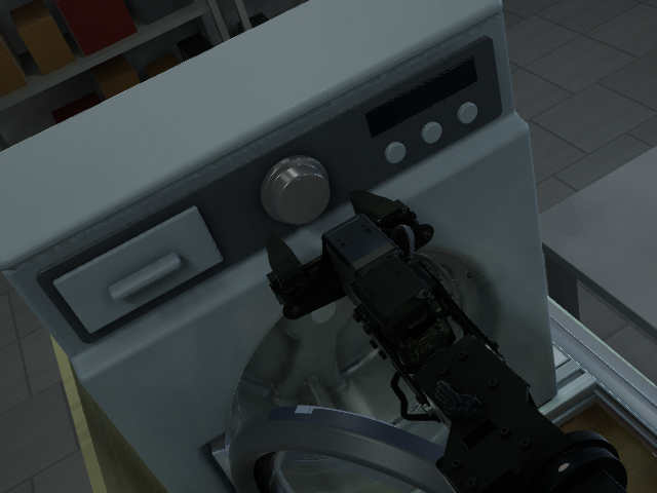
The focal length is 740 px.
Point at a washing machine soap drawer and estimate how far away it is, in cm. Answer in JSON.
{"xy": [109, 280], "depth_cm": 47.7}
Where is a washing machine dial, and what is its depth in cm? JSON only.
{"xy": [285, 199], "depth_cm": 49.0}
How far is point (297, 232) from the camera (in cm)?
53.6
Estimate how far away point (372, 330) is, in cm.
36.3
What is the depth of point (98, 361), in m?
0.501
